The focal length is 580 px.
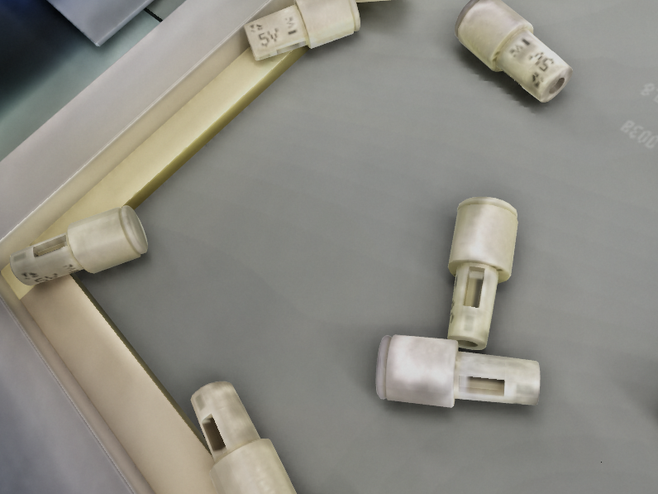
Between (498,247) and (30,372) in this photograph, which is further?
(30,372)

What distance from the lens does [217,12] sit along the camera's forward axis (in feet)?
0.79

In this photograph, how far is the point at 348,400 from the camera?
182 millimetres

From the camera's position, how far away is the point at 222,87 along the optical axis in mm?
239

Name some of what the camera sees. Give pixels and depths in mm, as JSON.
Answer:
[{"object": "white component", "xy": [417, 362], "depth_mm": 162}]

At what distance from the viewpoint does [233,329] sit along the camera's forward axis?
0.658 ft

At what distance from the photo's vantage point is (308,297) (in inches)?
7.83

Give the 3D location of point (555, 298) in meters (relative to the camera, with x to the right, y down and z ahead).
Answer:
(0.071, 0.016, 0.180)

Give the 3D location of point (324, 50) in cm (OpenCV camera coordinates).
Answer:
(-0.2, -8.1, 24.2)

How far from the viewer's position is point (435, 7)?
238 mm

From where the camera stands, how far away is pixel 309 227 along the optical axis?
0.21 meters

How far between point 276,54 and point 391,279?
0.351 feet

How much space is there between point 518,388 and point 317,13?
6.20 inches

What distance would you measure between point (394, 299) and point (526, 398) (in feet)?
0.17

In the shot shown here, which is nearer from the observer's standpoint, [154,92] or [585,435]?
[585,435]

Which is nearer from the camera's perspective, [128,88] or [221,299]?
[221,299]

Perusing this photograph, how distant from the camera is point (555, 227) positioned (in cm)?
18.9

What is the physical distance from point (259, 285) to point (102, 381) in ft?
0.20
